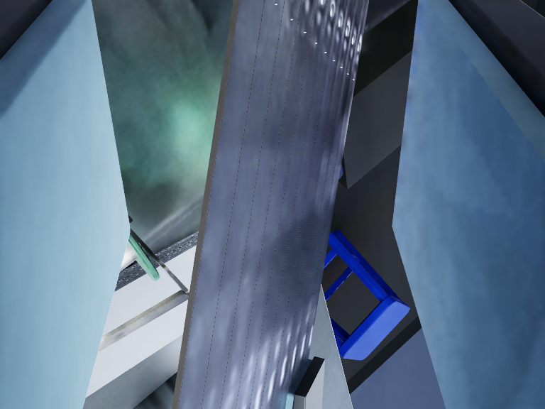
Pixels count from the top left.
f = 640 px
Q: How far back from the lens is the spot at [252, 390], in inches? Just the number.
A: 6.8
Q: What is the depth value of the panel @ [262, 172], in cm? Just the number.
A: 14.5
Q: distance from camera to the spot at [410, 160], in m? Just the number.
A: 0.067
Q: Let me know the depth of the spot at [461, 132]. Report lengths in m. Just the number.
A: 0.049
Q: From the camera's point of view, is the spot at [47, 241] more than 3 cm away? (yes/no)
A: Yes.
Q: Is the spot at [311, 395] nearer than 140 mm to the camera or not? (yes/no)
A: No.
